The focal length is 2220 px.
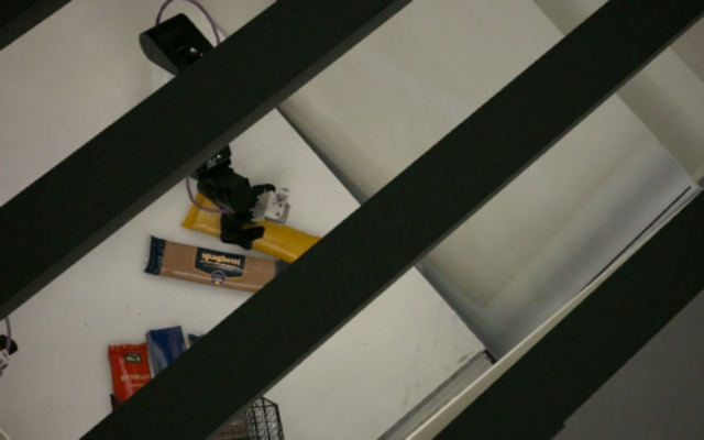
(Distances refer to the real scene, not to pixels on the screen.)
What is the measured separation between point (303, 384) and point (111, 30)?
0.842 meters

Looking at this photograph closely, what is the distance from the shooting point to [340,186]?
4.606m

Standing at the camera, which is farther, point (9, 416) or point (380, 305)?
point (380, 305)

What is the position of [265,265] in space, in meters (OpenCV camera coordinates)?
(-0.173, 0.092, 4.453)

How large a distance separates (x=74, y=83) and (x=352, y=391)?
845mm

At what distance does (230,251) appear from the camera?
176.28 inches

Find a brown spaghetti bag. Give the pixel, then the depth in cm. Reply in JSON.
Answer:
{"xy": [188, 267], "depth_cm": 440.6}

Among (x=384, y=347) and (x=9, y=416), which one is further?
(x=384, y=347)

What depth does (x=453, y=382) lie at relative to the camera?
4.524m

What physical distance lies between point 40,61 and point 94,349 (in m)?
0.623

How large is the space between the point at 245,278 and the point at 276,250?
0.310 ft

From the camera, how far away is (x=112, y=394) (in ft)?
14.012

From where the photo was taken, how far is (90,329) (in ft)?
14.197

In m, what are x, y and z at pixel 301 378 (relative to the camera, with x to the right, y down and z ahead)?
(-0.100, 0.316, 4.414)

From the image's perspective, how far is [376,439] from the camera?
4411 mm

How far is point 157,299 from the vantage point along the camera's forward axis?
439.2 centimetres

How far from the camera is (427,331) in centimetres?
453.4

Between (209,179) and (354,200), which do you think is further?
(354,200)
